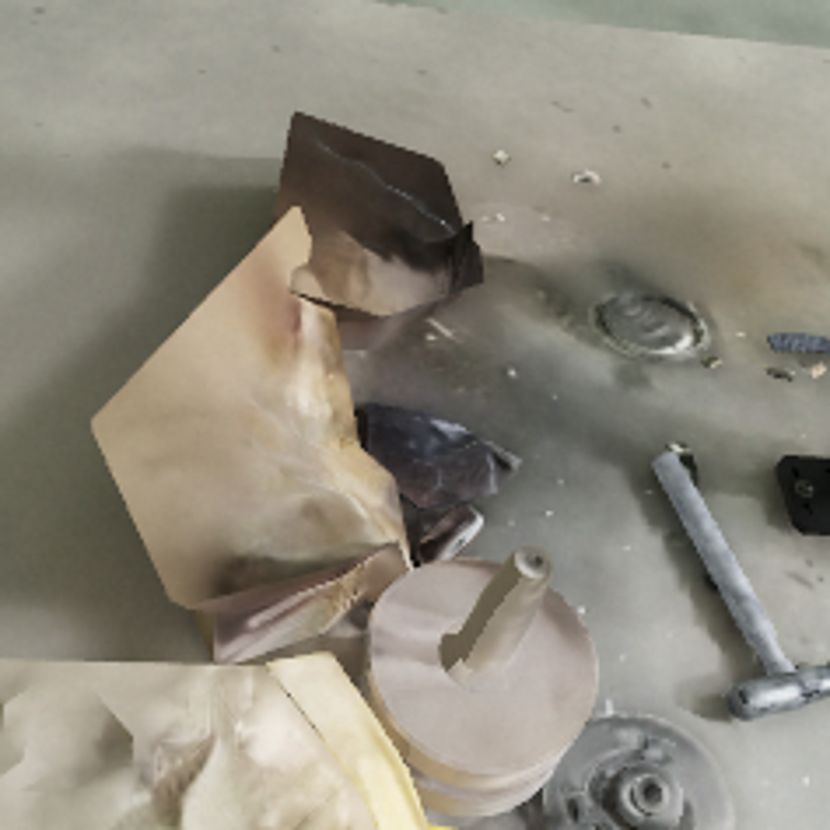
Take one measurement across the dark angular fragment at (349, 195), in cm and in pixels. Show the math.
Physical size ~ 21.0 cm
Endpoints: (309, 115), (414, 325)
Apparent size = sqrt((414 - 309)**2 + (325 - 115)**2) = 235 px
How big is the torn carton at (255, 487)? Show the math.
Physical size ~ 23.0 cm
Endpoints: (194, 311), (308, 637)
Apparent size = sqrt((308 - 194)**2 + (637 - 311)**2) = 345 px
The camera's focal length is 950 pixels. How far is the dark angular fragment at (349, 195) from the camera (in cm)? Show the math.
Depth = focal length * physical size / apparent size = 950 * 21.0 / 235 = 84.9 cm
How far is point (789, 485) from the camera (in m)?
0.754
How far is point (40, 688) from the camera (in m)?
0.451
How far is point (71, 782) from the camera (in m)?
0.440
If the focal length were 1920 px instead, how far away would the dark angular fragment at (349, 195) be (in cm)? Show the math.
Depth = focal length * physical size / apparent size = 1920 * 21.0 / 235 = 171.6 cm
